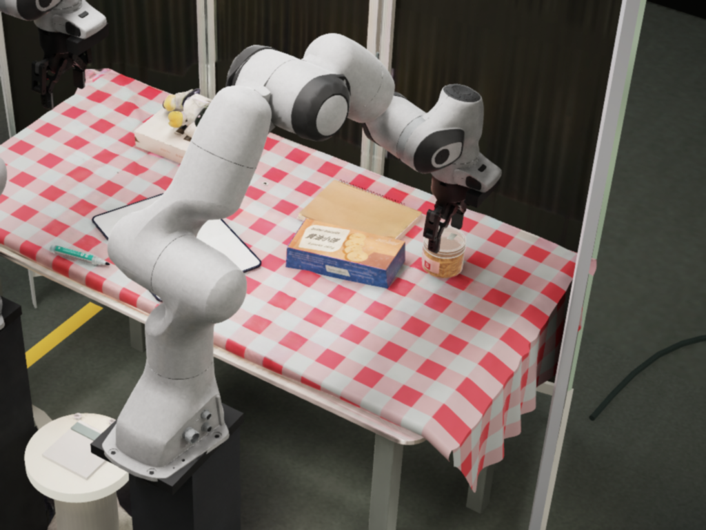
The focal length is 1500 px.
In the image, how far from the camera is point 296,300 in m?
2.835

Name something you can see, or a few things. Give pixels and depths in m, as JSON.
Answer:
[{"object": "white box", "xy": [144, 143], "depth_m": 3.185}, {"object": "green marker", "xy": [99, 261], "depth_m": 2.882}, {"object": "clear plastic jar", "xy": [456, 267], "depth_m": 2.893}]

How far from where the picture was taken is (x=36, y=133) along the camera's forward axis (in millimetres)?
3226

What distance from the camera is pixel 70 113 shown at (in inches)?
129.49

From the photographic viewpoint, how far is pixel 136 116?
328.7 cm

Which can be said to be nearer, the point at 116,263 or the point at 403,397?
the point at 116,263

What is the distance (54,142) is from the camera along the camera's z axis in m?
3.202

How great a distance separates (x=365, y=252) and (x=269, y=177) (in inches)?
14.42

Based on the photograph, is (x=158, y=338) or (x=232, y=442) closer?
(x=158, y=338)

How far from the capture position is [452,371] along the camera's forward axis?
2701 mm

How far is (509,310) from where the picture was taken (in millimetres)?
2839

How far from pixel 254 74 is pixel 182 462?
0.651 m

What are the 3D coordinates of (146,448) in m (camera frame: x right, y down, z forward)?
(-0.337, 0.300, 2.443)

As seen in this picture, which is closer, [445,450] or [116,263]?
[116,263]

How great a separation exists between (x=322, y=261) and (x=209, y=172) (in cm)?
63.8

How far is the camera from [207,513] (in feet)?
8.631

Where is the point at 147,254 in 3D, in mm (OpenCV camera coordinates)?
(-319, -17, 2317)

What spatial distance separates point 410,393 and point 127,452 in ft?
1.688
